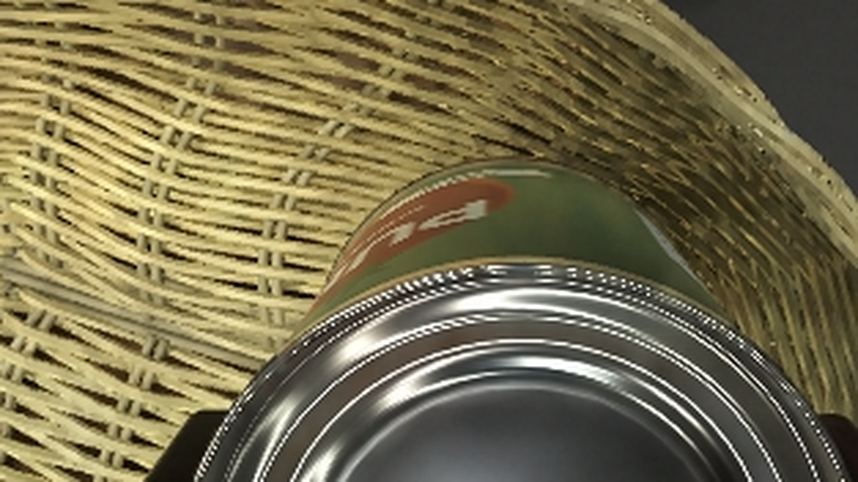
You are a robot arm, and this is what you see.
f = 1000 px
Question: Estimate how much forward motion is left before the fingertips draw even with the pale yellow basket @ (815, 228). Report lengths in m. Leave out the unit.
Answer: 0.022

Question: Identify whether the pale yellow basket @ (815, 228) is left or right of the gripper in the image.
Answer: right

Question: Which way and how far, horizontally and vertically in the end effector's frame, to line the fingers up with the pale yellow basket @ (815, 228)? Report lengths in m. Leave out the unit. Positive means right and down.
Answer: [0.045, -0.026]

